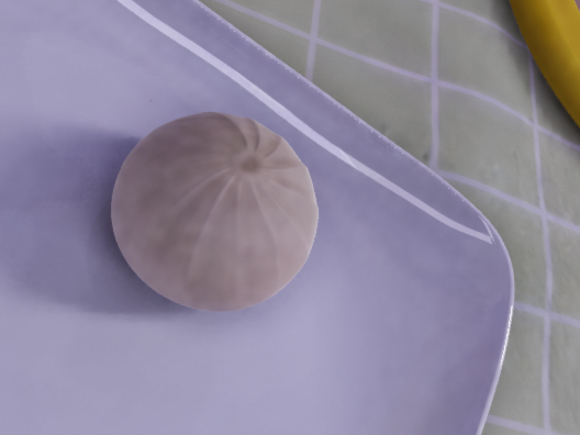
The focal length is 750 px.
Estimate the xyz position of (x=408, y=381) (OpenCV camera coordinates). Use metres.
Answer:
(0.033, 0.046, 0.210)

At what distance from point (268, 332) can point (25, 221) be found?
0.069 meters

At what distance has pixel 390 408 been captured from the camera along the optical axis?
0.206 meters

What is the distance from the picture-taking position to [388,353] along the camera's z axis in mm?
213

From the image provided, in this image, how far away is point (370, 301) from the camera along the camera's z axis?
218 mm

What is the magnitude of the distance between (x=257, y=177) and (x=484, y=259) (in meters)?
0.082

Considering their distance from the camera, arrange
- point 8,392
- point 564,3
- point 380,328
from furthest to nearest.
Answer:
point 564,3 > point 380,328 > point 8,392

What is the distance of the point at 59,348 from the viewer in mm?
179

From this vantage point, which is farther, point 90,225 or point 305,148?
point 305,148

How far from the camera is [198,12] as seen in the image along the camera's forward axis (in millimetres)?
220

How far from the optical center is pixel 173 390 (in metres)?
0.186

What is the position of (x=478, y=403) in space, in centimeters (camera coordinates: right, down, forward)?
(5.1, 5.0, 20.2)

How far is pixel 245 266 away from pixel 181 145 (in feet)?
0.104

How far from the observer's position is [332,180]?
227mm

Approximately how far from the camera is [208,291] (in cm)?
17.5

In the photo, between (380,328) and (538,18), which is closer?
(380,328)

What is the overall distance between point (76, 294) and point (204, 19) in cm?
8.9
